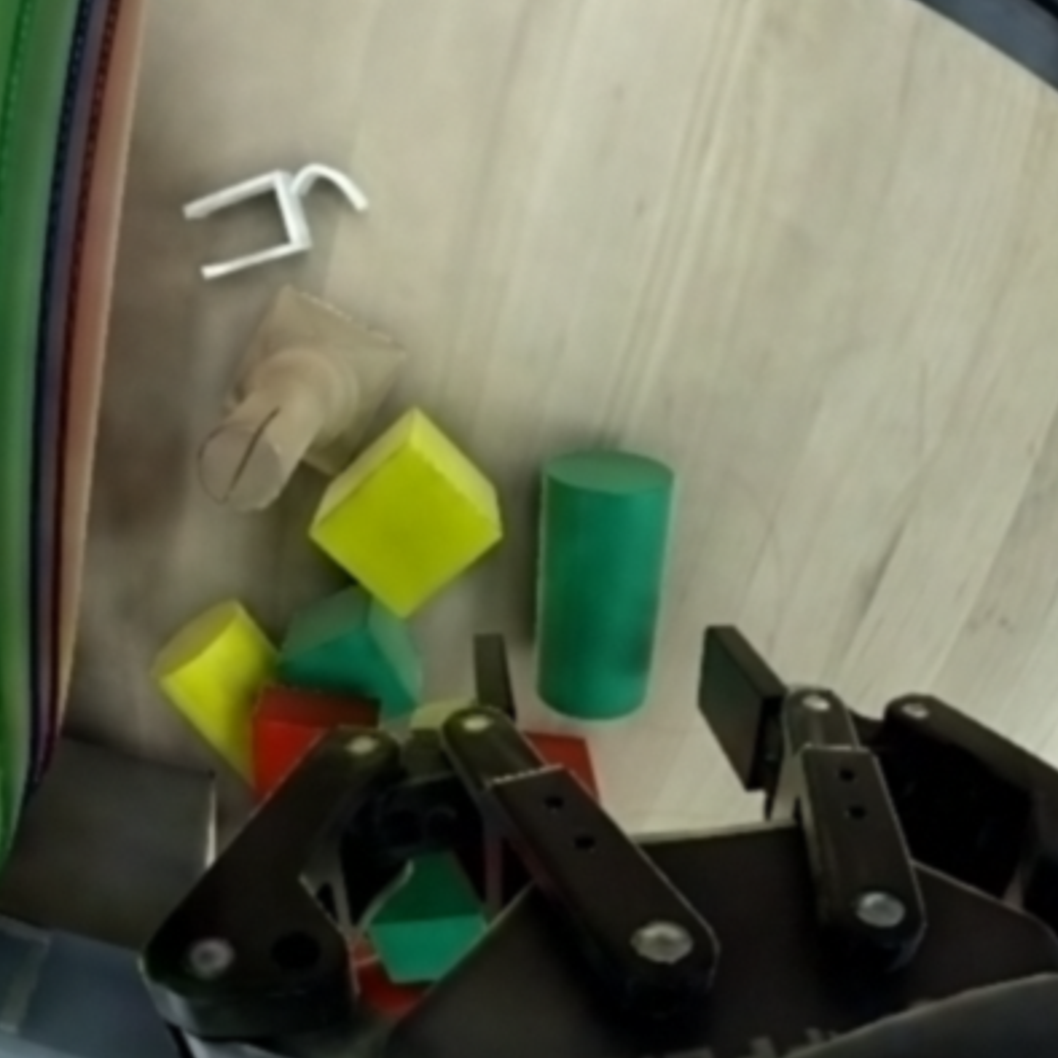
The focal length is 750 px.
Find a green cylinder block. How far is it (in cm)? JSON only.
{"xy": [592, 581], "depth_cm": 16.2}
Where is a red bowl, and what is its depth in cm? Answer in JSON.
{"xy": [106, 167], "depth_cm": 7.5}
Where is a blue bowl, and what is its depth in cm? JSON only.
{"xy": [44, 516], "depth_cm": 8.3}
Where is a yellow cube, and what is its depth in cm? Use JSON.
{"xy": [382, 500], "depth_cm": 15.0}
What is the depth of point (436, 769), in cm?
11.6
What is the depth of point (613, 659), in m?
0.171
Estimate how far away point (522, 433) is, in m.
0.177
